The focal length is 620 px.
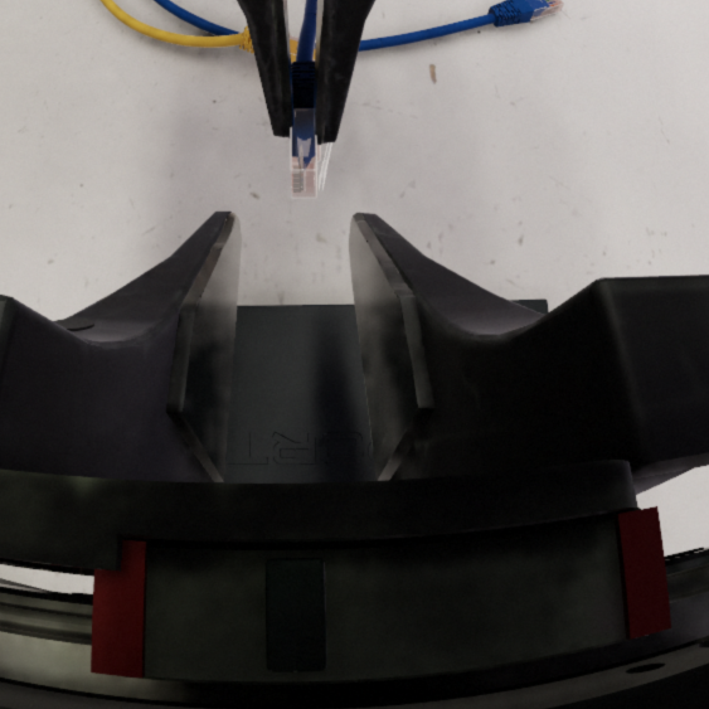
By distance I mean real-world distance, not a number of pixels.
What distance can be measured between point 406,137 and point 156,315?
0.206 meters

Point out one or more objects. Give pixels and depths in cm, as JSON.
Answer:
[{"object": "yellow ethernet cable", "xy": [174, 39], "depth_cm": 25.3}]

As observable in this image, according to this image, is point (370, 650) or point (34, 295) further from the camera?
point (34, 295)

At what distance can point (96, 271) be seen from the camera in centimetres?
23.6

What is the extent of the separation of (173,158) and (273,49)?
13.7 cm

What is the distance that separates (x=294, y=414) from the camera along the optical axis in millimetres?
205

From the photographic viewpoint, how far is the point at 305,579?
0.030 metres

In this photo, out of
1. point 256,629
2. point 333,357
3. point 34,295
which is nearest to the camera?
point 256,629

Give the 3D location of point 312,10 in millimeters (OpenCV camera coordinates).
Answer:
(-12, -111, 178)

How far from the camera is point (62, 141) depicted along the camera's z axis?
247 mm

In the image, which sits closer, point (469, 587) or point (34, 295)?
point (469, 587)

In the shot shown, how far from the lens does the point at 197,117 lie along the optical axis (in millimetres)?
254

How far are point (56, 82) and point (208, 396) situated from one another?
23.5cm

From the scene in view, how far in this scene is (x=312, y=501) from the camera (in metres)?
0.031

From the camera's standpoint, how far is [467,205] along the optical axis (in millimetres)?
254

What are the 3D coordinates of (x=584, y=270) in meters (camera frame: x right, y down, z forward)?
(0.100, -0.033, 0.252)

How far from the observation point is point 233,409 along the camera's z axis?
204 mm
